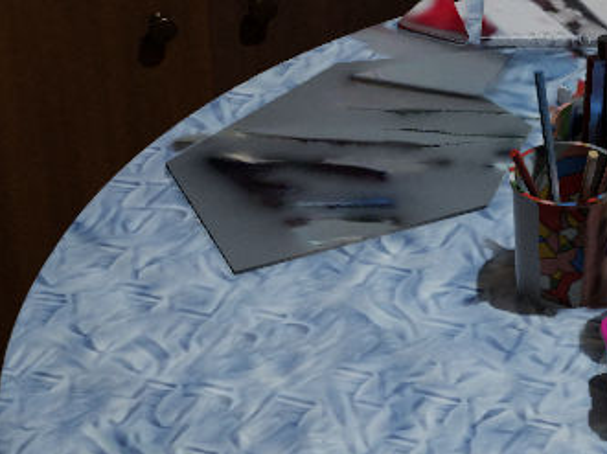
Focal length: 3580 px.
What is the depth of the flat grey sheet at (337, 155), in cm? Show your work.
Actual size ≈ 31.0 cm
Endpoints: (184, 196), (508, 110)
Apparent size = √((508 - 184)² + (196 - 110)²) = 335 px
Distance from the camera = focal length × actual size / apparent size = 3580 × 31.0 / 335 = 331.3 cm
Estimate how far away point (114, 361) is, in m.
2.949
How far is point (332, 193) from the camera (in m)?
3.125
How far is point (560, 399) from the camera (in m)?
2.884
